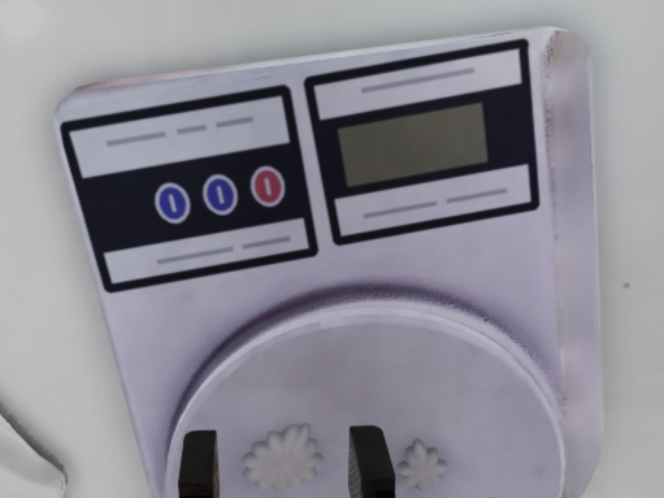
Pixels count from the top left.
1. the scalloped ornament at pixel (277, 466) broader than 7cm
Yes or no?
No.
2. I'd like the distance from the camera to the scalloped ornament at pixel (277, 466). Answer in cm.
About 23.0cm.
